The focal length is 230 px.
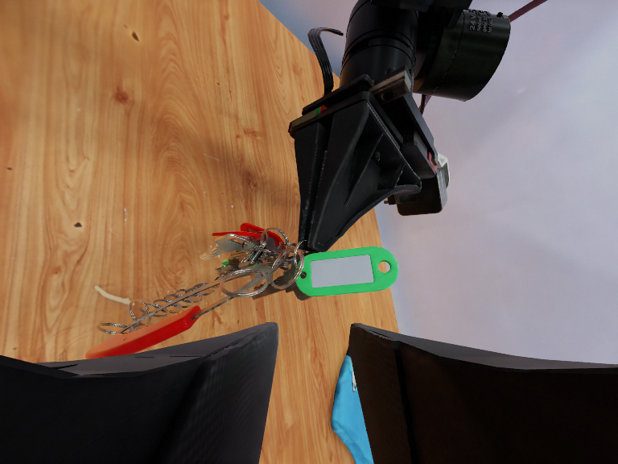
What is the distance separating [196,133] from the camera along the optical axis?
305 millimetres

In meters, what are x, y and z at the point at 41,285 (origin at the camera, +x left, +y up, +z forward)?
(0.206, -0.041, 0.178)

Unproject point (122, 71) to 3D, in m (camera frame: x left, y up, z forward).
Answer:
(0.205, 0.177, 0.255)

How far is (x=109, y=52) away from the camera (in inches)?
9.79

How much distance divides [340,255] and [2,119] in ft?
0.932

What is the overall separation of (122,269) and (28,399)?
0.261m

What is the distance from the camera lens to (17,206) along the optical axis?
0.584 feet

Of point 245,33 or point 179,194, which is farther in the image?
point 245,33

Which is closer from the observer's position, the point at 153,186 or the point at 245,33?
the point at 153,186

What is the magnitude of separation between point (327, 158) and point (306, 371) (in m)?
0.342

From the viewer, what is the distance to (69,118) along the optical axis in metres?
0.213

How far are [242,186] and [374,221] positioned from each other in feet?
1.407

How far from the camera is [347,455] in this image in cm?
38.0

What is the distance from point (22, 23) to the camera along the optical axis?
203 millimetres

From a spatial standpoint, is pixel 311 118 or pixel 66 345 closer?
pixel 311 118

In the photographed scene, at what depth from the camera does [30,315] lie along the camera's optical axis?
0.172 meters

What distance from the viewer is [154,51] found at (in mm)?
286

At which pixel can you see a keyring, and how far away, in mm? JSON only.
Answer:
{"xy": [166, 331], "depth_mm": 96}
